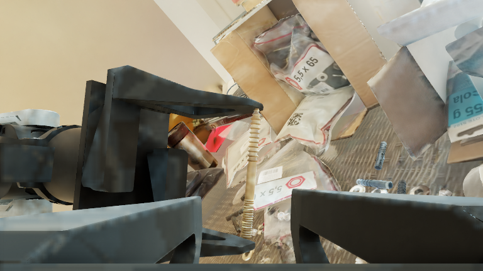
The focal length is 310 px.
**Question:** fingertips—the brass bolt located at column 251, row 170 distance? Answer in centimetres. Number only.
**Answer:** 5.2

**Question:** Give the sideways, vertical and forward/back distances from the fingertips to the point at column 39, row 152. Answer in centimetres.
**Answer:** 11.5 left, 0.1 up and 7.1 forward

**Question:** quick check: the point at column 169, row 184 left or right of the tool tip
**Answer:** left

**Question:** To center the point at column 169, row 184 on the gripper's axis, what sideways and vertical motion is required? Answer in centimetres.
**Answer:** 5.0 left and 3.0 down

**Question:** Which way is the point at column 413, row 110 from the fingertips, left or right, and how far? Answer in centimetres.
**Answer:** 21.3 right

